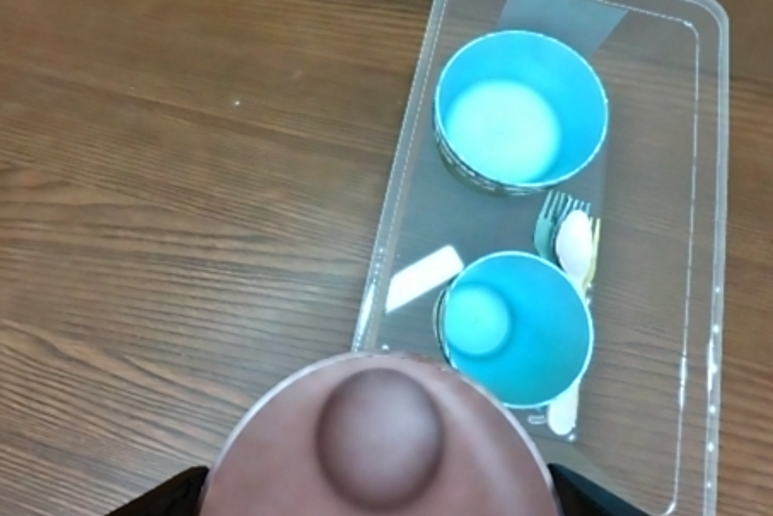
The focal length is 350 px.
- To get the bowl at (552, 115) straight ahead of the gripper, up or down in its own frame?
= up
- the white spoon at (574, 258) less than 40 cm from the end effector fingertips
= Yes.
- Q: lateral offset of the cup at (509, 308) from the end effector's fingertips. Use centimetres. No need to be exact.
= right 9
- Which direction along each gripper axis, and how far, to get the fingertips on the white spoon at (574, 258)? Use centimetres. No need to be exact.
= right 15, up 2 and forward 19
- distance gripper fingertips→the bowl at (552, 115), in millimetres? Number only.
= 294
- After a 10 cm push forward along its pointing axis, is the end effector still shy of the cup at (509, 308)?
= Yes.
